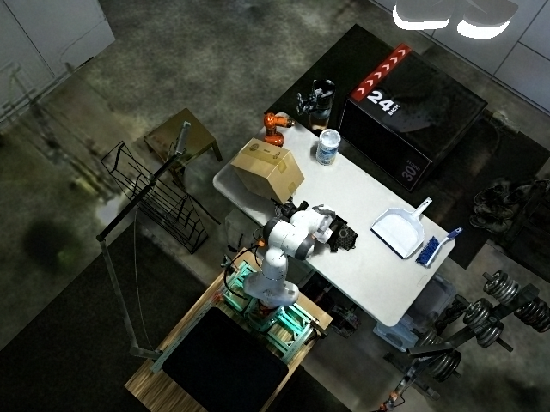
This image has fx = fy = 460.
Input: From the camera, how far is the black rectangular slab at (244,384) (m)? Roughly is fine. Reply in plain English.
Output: 2.1 m or so.
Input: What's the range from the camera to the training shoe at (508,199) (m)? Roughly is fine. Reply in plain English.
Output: I'd say 3.3 m.
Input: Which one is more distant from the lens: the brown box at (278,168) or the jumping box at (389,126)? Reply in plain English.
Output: The jumping box is the farther one.
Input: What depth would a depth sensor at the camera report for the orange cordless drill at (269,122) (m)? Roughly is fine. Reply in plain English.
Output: 2.4 m, roughly.
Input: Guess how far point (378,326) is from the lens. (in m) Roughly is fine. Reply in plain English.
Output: I'd say 2.9 m.
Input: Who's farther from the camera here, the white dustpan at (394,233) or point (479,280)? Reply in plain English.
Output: I think point (479,280).
